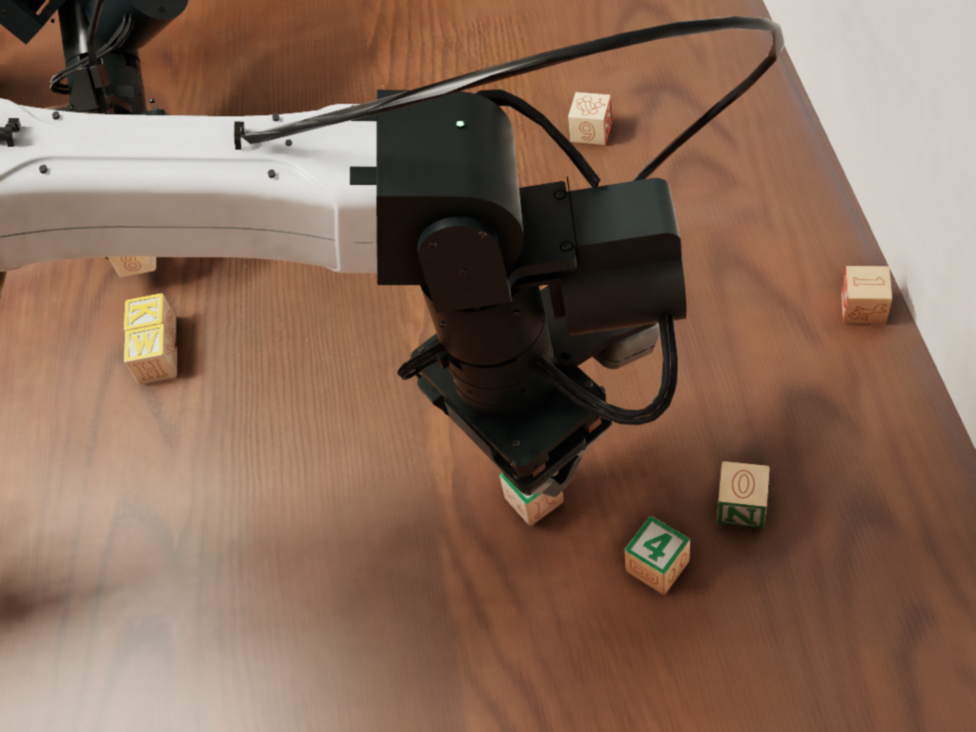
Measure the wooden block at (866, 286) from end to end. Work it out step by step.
Actual size ≈ 4.0 cm
Edges: (866, 266), (866, 323)
Size in pixels = 323 - 266 = 57 px
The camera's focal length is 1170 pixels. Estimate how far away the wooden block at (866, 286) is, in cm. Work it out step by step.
Distance = focal length · actual size / size in pixels = 1170 · 4.0 / 57 = 82.1 cm
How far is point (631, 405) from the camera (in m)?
0.817
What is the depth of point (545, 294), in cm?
67.1
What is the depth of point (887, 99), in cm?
79.4
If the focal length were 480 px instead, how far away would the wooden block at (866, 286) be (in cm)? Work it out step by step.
Distance = focal length · actual size / size in pixels = 480 · 4.0 / 57 = 33.7 cm
